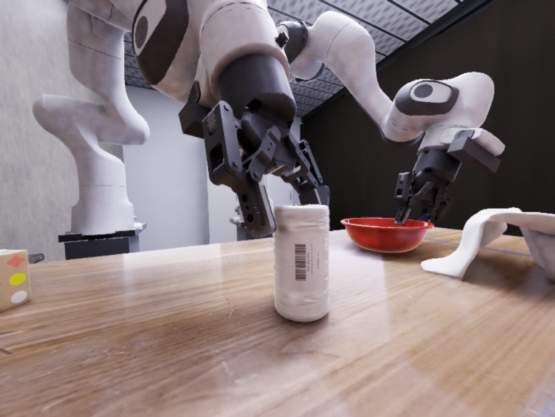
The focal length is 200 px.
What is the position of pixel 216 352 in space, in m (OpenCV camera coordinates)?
(-0.043, 0.100, 0.136)

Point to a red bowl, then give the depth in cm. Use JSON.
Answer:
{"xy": [410, 233], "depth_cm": 32.8}

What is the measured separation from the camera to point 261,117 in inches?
7.28

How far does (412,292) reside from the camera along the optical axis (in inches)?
8.51

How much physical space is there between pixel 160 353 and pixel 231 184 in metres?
0.13

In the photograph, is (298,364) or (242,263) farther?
(242,263)

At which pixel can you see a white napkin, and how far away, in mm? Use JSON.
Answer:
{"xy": [541, 237], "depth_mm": 236}

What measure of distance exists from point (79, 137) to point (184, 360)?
0.69 m

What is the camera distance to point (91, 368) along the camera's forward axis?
4.92 inches

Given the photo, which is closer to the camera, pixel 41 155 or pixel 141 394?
pixel 141 394

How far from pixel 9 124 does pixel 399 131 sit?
159.5cm

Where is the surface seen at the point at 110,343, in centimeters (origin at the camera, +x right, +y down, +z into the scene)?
(-12.5, 10.1, 14.6)

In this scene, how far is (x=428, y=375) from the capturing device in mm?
116

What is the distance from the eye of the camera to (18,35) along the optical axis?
0.97 m

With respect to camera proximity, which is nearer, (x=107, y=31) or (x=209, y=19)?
(x=209, y=19)

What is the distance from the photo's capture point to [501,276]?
25.4cm

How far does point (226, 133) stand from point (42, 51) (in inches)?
73.97

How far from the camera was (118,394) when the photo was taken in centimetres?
10.7

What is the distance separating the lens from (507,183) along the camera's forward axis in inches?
51.47
